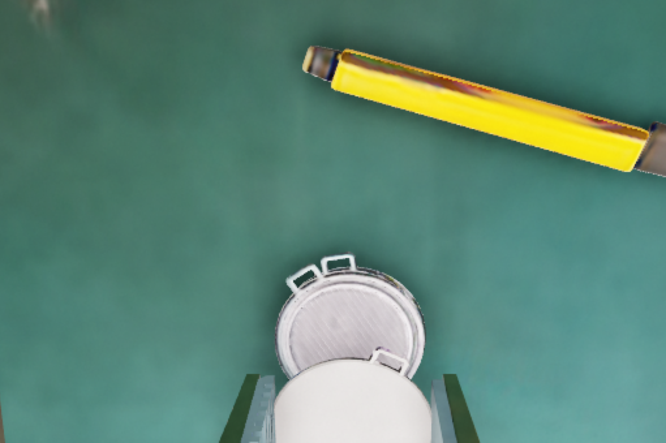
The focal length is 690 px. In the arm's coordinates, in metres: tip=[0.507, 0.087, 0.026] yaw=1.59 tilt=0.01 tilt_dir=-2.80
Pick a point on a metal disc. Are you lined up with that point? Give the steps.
Metal disc: at (326, 271)
Where the gripper would land: (352, 378)
Offset right in the image ≈ -0.007 m
Offset up in the image ≈ 0.032 m
Image right, in the arm's axes = (cos(yaw), sin(yaw)) = (cos(1.59), sin(1.59)) = (-0.019, 1.000)
Image up, in the arm's axes = (-sin(yaw), cos(yaw)) = (-1.000, -0.019)
Move = offset right × image right + offset up × image up = -0.007 × (-0.019, 1.000) + 0.032 × (-1.000, -0.019) = (-0.032, -0.008) m
New position = tip + move = (0.507, 0.087) + (-0.032, -0.008) = (0.475, 0.079) m
Length of the move = √((-0.032)² + (-0.008)²) = 0.033 m
Lined up (within 0.02 m)? 0.033 ≥ 0.02, so no
